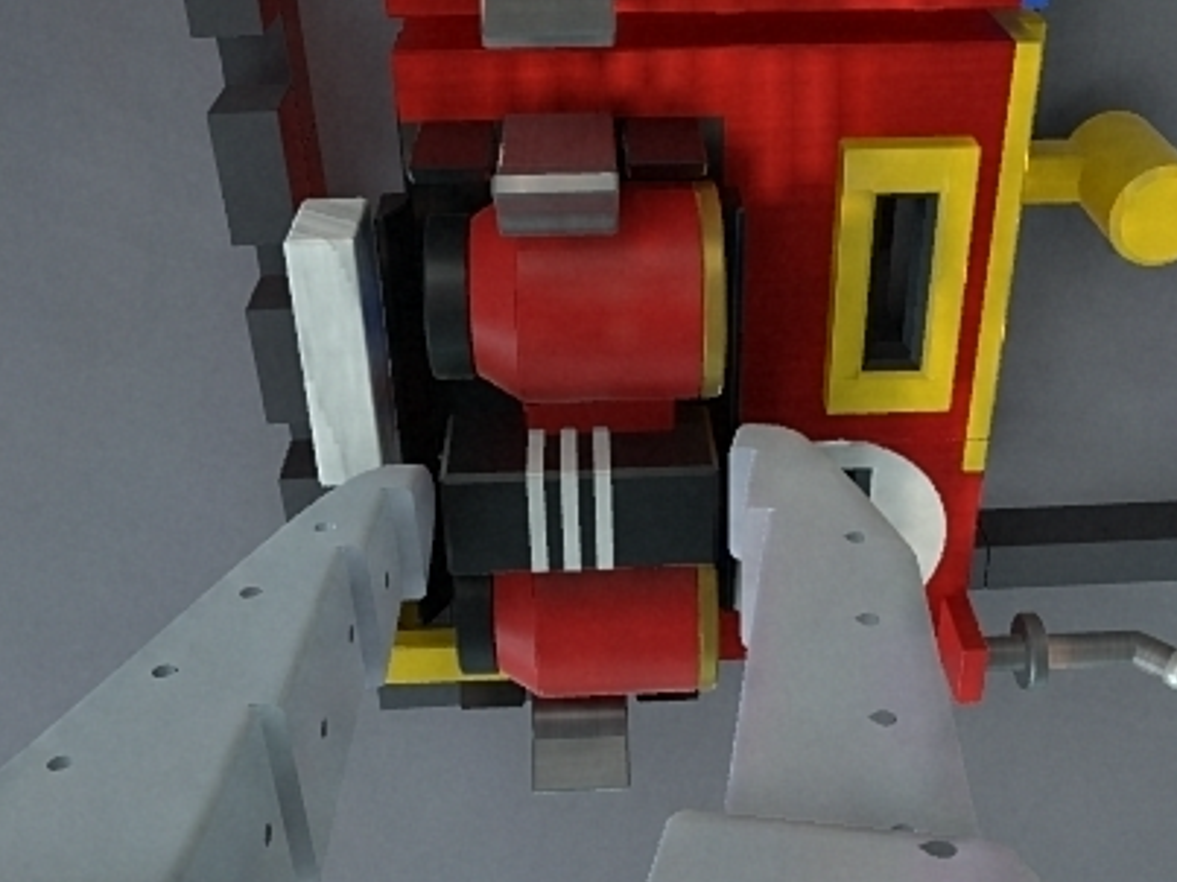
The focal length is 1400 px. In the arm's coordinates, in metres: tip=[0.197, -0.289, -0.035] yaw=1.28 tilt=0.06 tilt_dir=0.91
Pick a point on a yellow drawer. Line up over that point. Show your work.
Yellow drawer: at (1137, 173)
Where the gripper would land: (612, 469)
Error right in the image ≈ 0.059 m
Error up in the image ≈ 0.017 m
Image right, in the arm's axes = (cos(yaw), sin(yaw)) = (cos(1.28), sin(1.28)) = (0.287, 0.958)
Image up, in the arm's axes = (-sin(yaw), cos(yaw)) = (-0.958, 0.287)
Move = error right × image right + error up × image up = 0.059 × (0.287, 0.958) + 0.017 × (-0.958, 0.287) = (0.001, 0.061) m
New position = tip + move = (0.197, -0.289) + (0.001, 0.061) = (0.198, -0.228) m
Distance to move = √(0.001² + 0.061²) = 0.061 m
Already lined up (within 0.02 m)? 0.061 ≥ 0.02, so no
